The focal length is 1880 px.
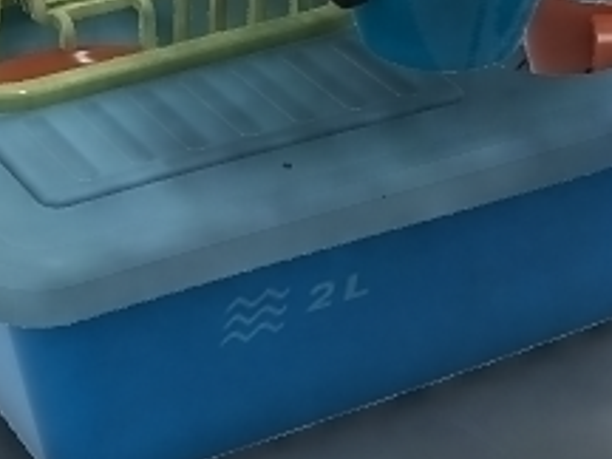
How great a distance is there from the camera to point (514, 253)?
0.546m

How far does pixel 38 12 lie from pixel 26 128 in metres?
0.150

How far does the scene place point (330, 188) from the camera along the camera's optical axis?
1.570 feet

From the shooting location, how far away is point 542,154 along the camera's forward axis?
1.662ft

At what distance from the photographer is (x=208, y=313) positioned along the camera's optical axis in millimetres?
494

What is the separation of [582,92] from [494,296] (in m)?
0.069

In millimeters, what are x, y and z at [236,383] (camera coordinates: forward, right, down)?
(519, -19, 42)

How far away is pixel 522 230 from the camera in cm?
54.0

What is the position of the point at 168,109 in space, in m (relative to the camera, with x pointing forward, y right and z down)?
(0.505, -0.037, -0.032)

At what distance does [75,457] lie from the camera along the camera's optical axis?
50.9cm

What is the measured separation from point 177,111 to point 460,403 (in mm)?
131

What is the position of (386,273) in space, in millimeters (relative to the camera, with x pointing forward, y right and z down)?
(521, 22, 12)

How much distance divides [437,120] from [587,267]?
91 mm

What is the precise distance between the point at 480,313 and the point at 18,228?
0.159 metres

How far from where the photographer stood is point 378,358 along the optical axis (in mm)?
545

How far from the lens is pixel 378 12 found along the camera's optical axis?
0.482 metres

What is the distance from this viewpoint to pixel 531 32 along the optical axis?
641mm
